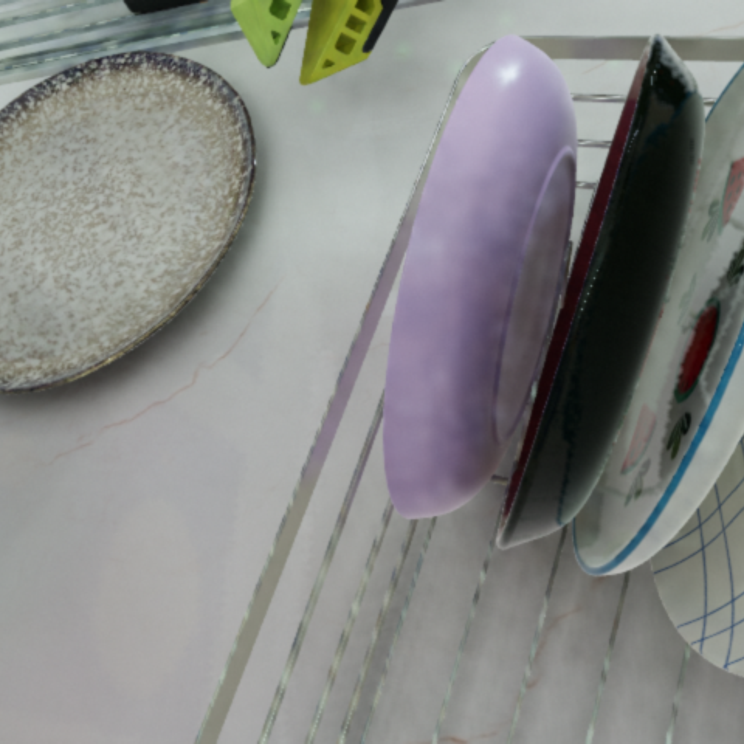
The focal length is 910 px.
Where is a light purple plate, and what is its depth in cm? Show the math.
Pixel: (464, 400)
Edge pixels: (422, 517), (536, 46)
Span in pixels = √((536 - 422)² + (517 - 46)²) = 485 px
Actual span ≈ 17.8 cm
Distance from the camera = focal length · actual span / span in pixels = 910 · 17.8 / 485 = 33.4 cm
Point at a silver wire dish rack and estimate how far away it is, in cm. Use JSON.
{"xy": [347, 377], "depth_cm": 38.7}
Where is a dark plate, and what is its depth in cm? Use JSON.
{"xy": [614, 307], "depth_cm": 27.0}
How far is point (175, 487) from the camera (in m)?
0.526
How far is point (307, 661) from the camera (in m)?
0.454
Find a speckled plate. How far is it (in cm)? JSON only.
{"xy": [117, 191], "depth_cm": 64.2}
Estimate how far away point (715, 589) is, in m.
0.333
